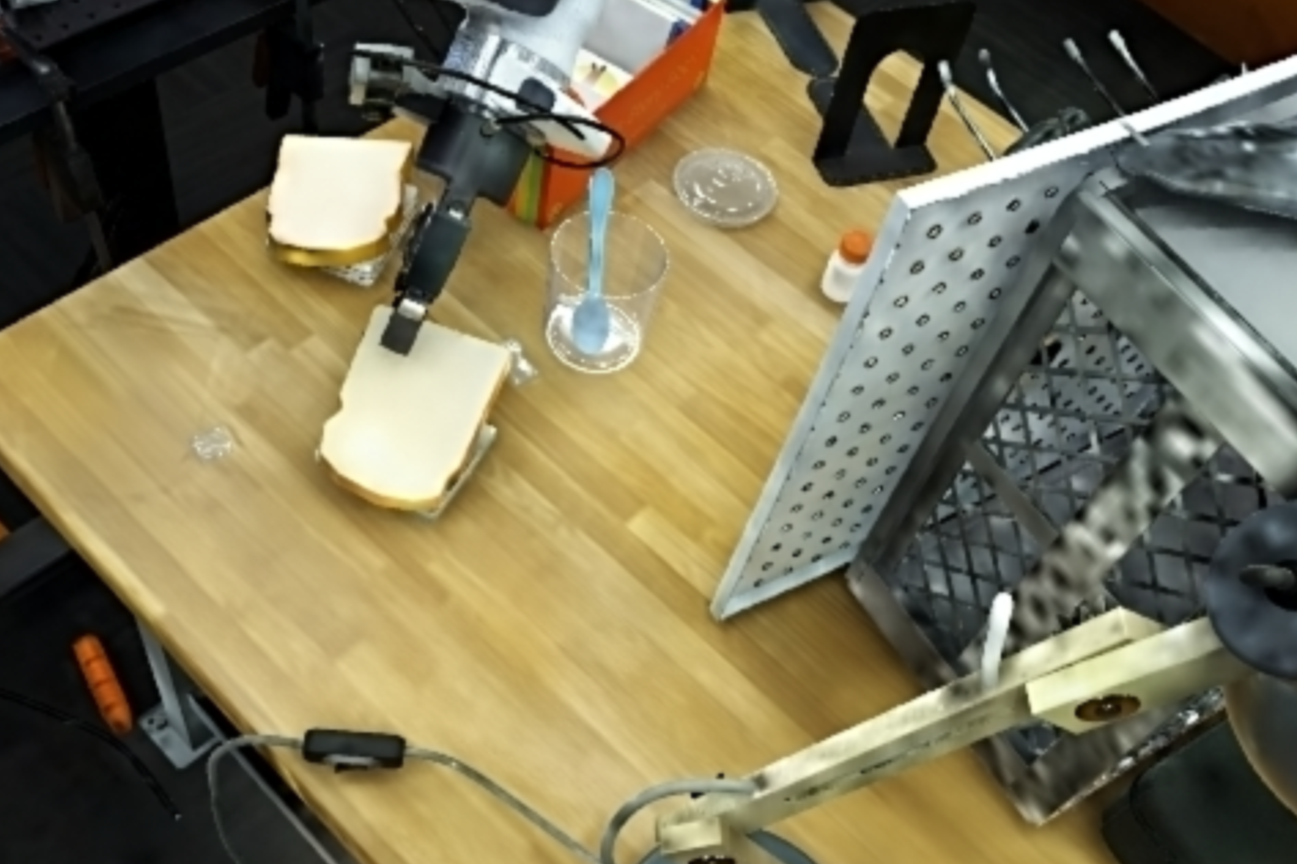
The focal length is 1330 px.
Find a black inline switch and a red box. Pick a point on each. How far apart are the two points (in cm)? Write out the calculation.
Black inline switch: pixel (357, 750), depth ≈ 82.4 cm
Red box: pixel (686, 69), depth ≈ 119.5 cm
Difference across the image ≈ 58.3 cm
Depth difference = 119.5 - 82.4 = 37.1 cm
Straight-line distance = √(difference across the image² + depth difference²) = √(58.3² + 37.1²) = 69.1 cm
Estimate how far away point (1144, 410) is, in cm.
108.8
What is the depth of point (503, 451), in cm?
98.9
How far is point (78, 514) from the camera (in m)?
0.91
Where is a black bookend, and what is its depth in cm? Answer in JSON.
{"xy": [840, 100], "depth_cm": 116.2}
